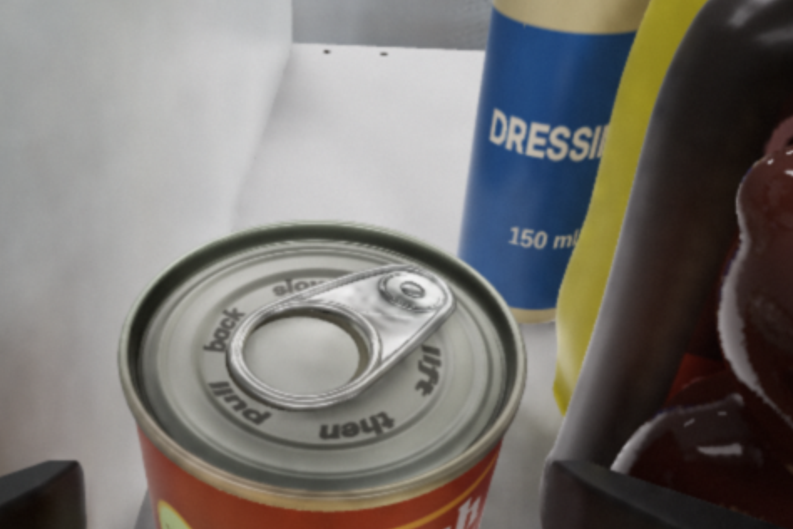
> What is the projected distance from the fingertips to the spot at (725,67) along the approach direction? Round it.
0.02 metres
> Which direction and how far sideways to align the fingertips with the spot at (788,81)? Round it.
0.06 metres right
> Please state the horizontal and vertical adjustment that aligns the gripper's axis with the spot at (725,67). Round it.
0.06 metres right, then 0.06 metres up
